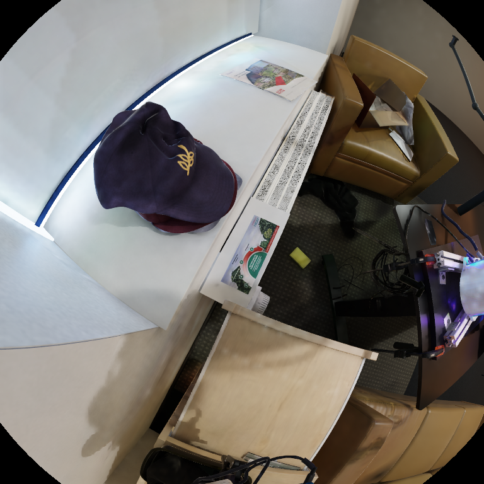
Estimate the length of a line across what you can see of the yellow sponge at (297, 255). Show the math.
Actual span ~ 11.2 cm
Opposite edges: (293, 250), (306, 264)
Span in the image = sqrt((306 - 293)**2 + (264 - 250)**2) = 19 px
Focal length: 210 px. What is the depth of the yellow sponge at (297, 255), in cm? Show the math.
Depth = focal length * actual span / span in the image = 210 * 11.2 / 19 = 123.8 cm
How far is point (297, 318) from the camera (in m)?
1.068
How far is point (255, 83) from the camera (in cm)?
53.3
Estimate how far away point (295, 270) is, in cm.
115.1
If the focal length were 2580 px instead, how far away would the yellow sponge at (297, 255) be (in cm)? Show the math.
Depth = focal length * actual span / span in the image = 2580 * 11.2 / 19 = 1520.8 cm
